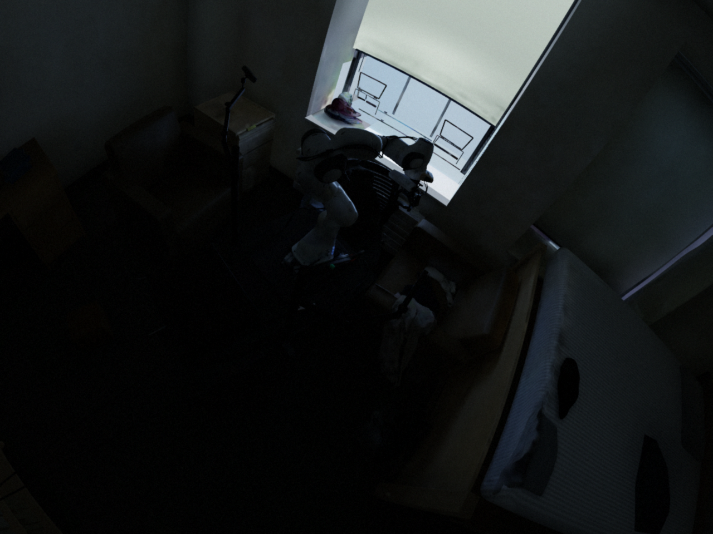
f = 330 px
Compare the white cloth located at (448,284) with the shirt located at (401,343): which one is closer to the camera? the shirt
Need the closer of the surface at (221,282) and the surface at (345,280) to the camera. the surface at (221,282)
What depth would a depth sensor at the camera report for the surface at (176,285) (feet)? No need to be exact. approx. 4 feet
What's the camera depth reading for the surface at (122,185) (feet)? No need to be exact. approx. 5 feet
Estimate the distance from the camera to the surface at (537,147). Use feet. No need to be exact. approx. 5 feet
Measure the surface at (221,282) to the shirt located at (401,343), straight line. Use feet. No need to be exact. approx. 3 feet
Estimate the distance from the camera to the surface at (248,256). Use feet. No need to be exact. approx. 5 feet
